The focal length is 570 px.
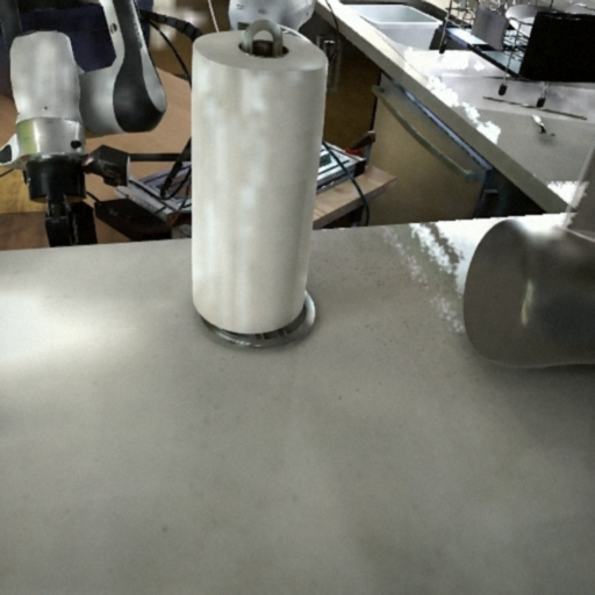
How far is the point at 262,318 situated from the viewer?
0.60m

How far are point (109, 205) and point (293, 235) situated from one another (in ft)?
2.16

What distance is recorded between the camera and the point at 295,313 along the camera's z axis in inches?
24.73

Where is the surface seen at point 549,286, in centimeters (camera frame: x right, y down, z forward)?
(23.1, -1.0, 52.1)

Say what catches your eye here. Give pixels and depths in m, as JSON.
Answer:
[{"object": "black rectangular panel", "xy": [566, 45], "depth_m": 1.228}, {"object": "paper towel holder", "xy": [264, 343], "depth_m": 0.604}, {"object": "dish rack", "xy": [502, 37], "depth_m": 1.334}, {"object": "white paper towel roll", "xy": [265, 145], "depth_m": 0.467}]

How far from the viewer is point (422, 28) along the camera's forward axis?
193.5cm

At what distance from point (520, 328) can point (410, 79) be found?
3.541 ft

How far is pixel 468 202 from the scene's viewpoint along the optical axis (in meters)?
1.24

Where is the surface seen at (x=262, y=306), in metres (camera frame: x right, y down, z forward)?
(-0.037, 0.009, 0.585)

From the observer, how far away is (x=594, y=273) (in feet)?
1.75

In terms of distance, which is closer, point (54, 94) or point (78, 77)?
point (54, 94)

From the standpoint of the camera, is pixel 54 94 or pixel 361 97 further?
pixel 361 97

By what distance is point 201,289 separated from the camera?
596mm

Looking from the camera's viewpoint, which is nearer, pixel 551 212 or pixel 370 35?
pixel 551 212

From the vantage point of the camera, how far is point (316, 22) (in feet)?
6.84

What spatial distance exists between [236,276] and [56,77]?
0.43 metres

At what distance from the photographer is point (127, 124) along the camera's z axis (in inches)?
33.04

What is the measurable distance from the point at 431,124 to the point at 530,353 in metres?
0.94
